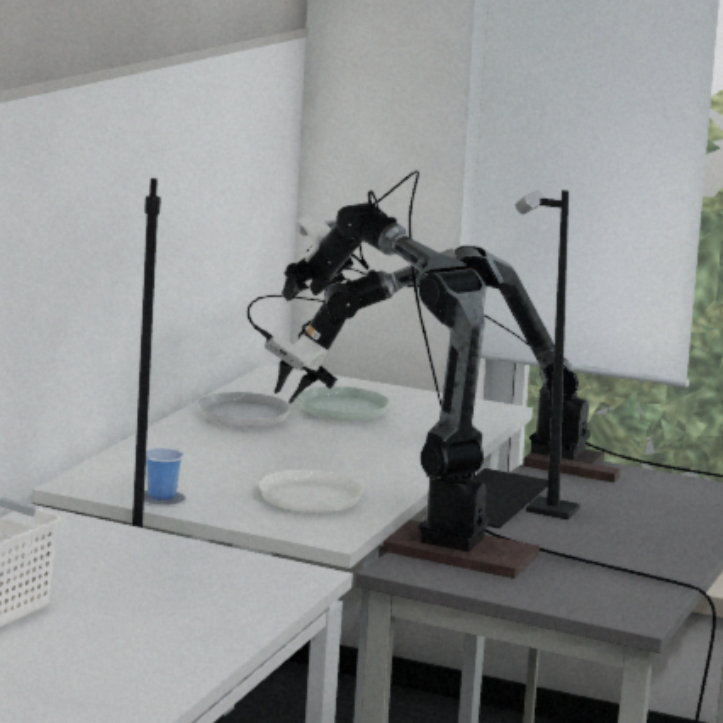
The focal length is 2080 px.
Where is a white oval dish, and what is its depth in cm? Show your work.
Position in the image: (316, 496)
Edge pixels: (261, 491), (362, 491)
Apparent size = 362 − 261 = 101 px
Actual size ≈ 17.9 cm
Depth = focal length × actual size / apparent size = 2080 × 17.9 / 101 = 368.6 cm
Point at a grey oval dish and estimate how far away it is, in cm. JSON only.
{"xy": [218, 406], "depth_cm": 418.2}
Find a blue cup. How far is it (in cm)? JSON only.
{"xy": [158, 467], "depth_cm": 358.8}
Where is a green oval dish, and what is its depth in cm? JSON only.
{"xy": [325, 397], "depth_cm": 426.8}
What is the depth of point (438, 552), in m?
3.48
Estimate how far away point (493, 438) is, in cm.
404.2
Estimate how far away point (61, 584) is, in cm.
321.1
